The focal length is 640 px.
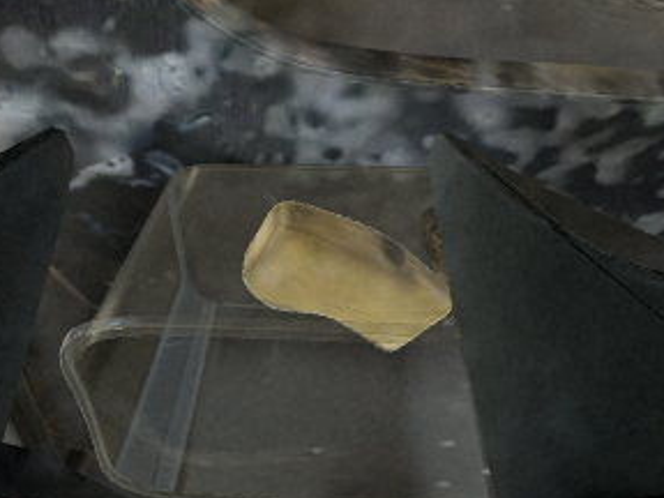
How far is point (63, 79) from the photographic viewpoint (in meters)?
0.223

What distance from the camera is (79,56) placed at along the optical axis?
0.215 meters

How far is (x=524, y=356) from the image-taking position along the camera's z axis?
0.111 metres

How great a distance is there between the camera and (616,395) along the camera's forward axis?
0.278 feet

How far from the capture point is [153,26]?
0.206 meters

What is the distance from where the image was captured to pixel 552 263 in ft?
0.320
